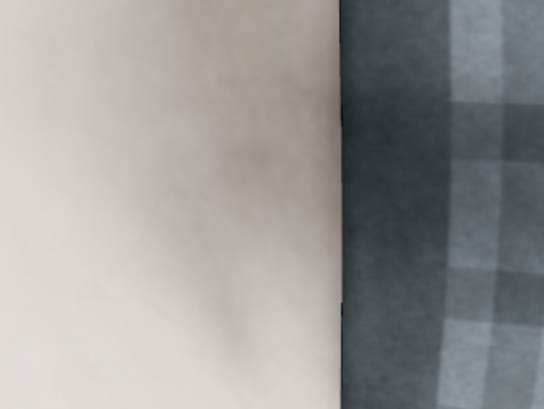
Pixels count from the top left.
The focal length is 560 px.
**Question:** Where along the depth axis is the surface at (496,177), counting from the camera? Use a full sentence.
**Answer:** Measured from the camera, the surface at (496,177) is 12.5 centimeters away.

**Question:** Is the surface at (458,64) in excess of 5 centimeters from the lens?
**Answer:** yep

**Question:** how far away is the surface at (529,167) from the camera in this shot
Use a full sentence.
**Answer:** The estimated depth of the surface at (529,167) from the camera is 12.2 centimeters.

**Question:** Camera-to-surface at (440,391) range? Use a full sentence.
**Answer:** From the viewpoint of this photo, the surface at (440,391) is 13.9 centimeters away.

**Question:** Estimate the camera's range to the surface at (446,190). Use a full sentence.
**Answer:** The picture puts the surface at (446,190) at a depth of 13.1 centimeters.

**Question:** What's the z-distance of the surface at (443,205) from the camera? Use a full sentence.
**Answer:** The distance from the camera to the surface at (443,205) comes out to 13.2 centimeters.

